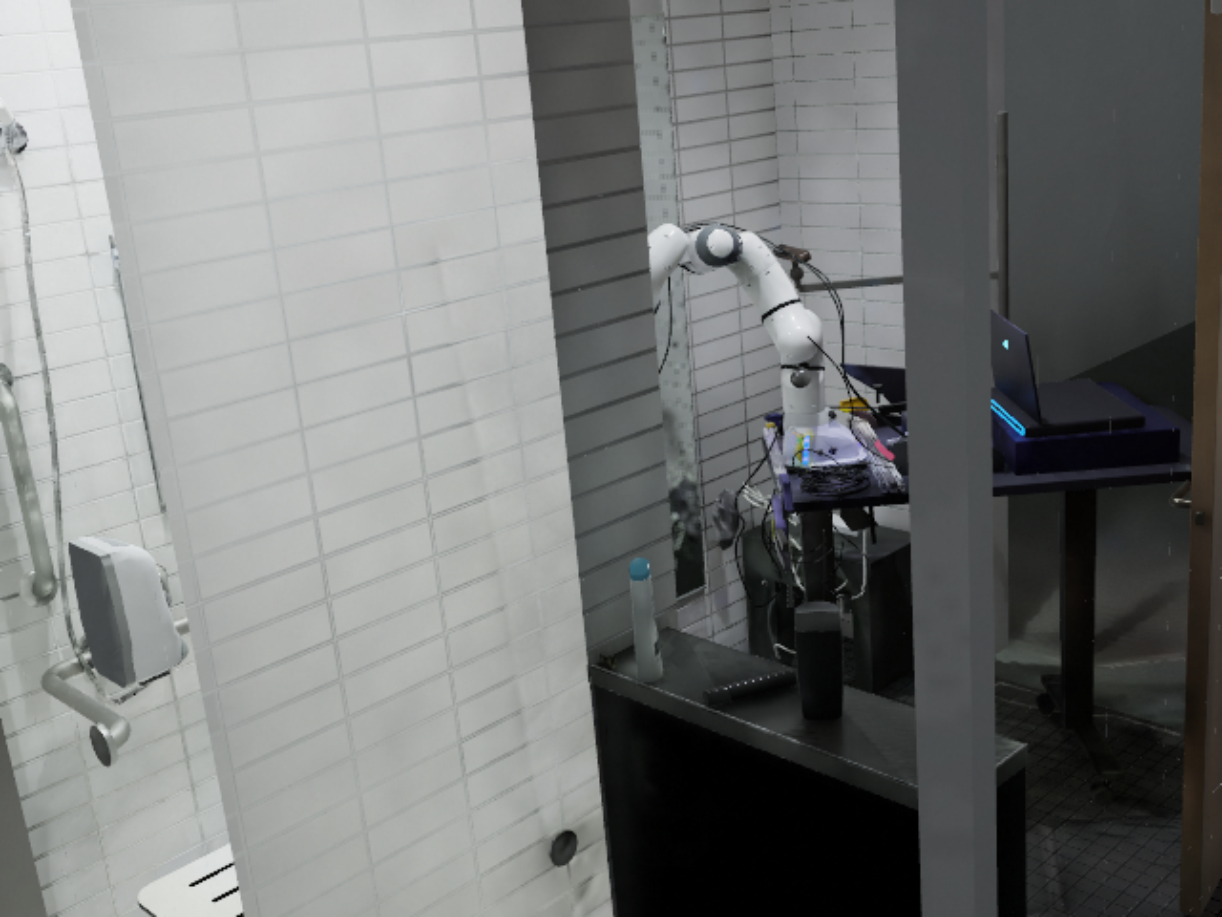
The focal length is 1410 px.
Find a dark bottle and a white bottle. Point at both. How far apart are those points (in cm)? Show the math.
Dark bottle: pixel (814, 631), depth ≈ 230.4 cm
White bottle: pixel (644, 602), depth ≈ 250.9 cm
Gap across the image ≈ 27.5 cm
Depth gap = 250.9 - 230.4 = 20.5 cm
Straight-line distance = sqrt(gap across the image^2 + depth gap^2) = sqrt(27.5^2 + 20.5^2) = 34.3 cm
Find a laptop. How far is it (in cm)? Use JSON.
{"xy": [1018, 386], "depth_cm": 355.5}
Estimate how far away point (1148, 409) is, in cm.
359.7
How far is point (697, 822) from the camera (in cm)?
253.1
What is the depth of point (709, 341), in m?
4.373
